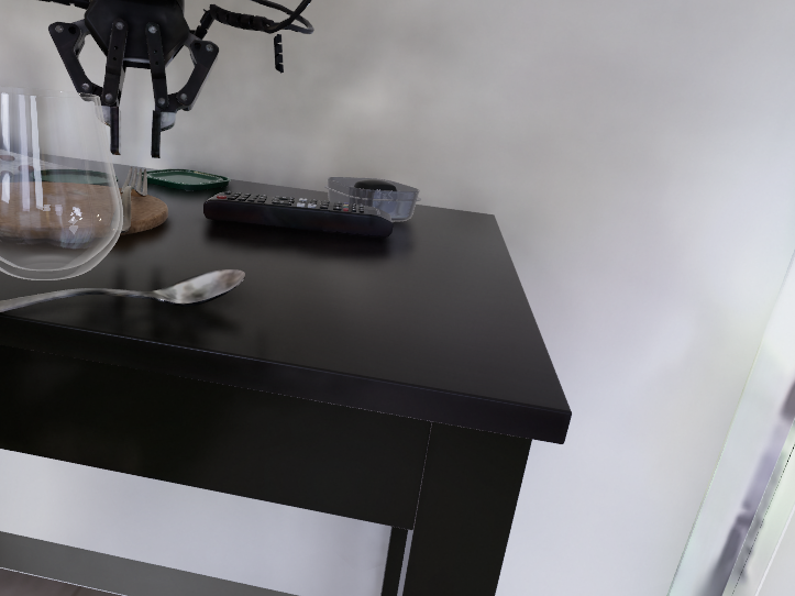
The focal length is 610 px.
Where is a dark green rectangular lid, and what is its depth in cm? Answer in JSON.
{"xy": [197, 179], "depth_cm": 74.1}
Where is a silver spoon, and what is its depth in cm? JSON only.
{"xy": [196, 293], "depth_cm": 36.8}
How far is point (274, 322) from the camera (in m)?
0.348
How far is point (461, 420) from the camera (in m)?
0.294
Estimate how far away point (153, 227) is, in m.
0.514
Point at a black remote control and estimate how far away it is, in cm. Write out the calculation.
Pixel: (258, 211)
Endpoints: (204, 203), (393, 223)
Apparent span = sqrt((393 - 204)^2 + (223 - 203)^2) = 190 px
True span ≈ 17.2 cm
Depth = focal length * true span / apparent span = 610 * 17.2 / 190 = 55.2 cm
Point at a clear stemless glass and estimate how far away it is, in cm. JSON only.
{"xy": [31, 159], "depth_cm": 32.8}
